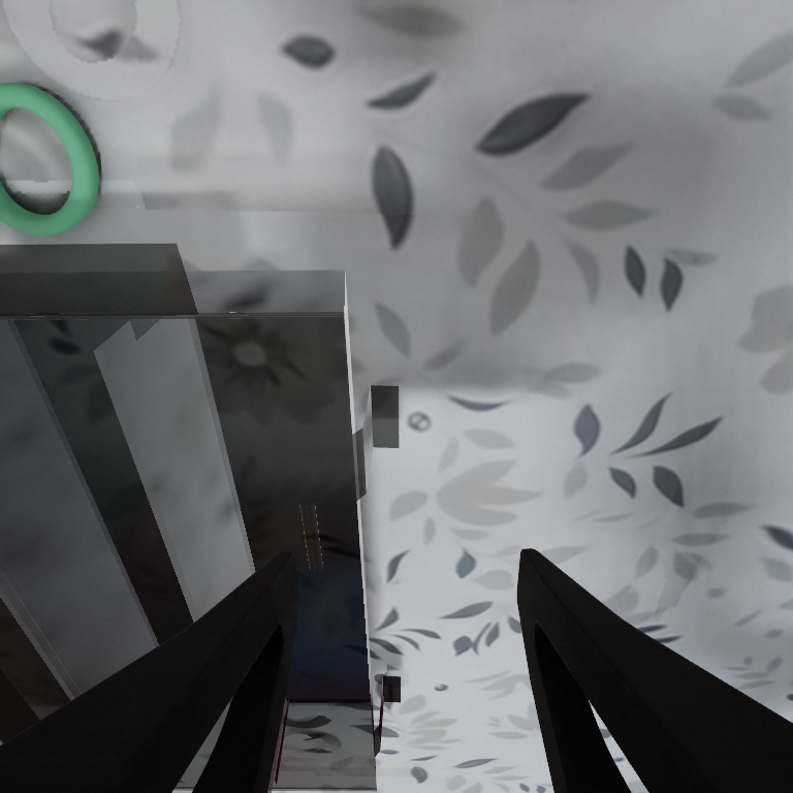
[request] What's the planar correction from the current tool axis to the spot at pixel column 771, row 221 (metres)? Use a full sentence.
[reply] The in-plane displacement from the gripper axis to the spot at pixel column 771, row 221 amounts to 0.121 metres right and 0.065 metres up.
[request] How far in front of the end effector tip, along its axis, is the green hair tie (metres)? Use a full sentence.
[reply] The approach-axis offset between the TCP and the green hair tie is 0.080 metres.
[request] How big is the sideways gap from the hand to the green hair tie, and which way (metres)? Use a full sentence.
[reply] The left/right displacement of the green hair tie relative to the tool tip is 0.100 metres left.
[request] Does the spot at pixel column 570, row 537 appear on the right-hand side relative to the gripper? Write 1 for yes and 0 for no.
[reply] 1
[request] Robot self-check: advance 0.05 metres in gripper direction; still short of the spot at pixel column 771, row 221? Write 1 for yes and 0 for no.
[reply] 1
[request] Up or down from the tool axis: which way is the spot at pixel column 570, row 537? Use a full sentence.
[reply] In the gripper's frame, the vertical direction toward the spot at pixel column 570, row 537 is down.
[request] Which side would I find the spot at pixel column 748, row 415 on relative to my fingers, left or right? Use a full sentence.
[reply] The side of the gripper that the spot at pixel column 748, row 415 is on is the right.
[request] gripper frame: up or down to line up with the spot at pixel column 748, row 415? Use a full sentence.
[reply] To aim directly at the spot at pixel column 748, row 415, the end effector must shift, in its own frame, down.
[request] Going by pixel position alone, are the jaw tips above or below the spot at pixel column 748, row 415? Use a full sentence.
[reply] In the camera image, the jaw tips are below the spot at pixel column 748, row 415.
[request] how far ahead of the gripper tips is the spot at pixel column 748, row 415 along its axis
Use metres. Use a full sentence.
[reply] The axial distance from the jaws to the spot at pixel column 748, row 415 is 0.106 metres.
